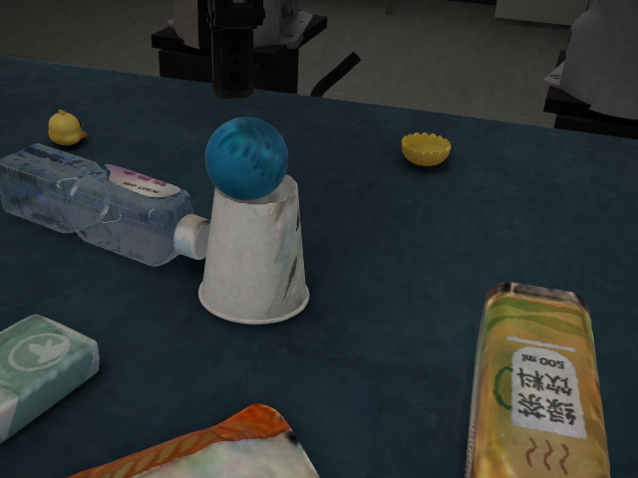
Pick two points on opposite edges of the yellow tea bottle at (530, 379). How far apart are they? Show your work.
True size ≈ 6.1 cm
Endpoints: (473, 379), (599, 379)
Apparent size = 599 - 473 = 126 px
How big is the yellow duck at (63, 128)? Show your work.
True size ≈ 3.3 cm
Endpoints: (51, 116), (77, 142)
Apparent size = √((77 - 51)² + (142 - 116)²) = 37 px
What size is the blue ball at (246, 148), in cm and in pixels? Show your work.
True size ≈ 5.0 cm
Endpoints: (246, 116), (246, 200)
Apparent size = 200 - 116 = 84 px
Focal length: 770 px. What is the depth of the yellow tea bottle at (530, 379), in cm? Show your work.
Depth = focal length · true size / apparent size = 770 · 6.1 / 126 = 37.3 cm
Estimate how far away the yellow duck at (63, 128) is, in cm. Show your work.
Depth = focal length · true size / apparent size = 770 · 3.3 / 37 = 68.7 cm
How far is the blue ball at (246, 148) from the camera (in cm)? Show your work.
Depth = focal length · true size / apparent size = 770 · 5.0 / 84 = 45.8 cm
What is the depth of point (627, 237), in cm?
62.2
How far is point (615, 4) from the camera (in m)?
0.805
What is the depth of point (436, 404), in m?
0.443
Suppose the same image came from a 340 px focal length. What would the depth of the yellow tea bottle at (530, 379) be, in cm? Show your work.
Depth = focal length · true size / apparent size = 340 · 6.1 / 126 = 16.5 cm
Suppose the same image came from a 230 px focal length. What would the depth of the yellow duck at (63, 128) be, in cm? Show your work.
Depth = focal length · true size / apparent size = 230 · 3.3 / 37 = 20.5 cm
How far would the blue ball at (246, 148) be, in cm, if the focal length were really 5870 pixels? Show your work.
Depth = focal length · true size / apparent size = 5870 · 5.0 / 84 = 349.4 cm
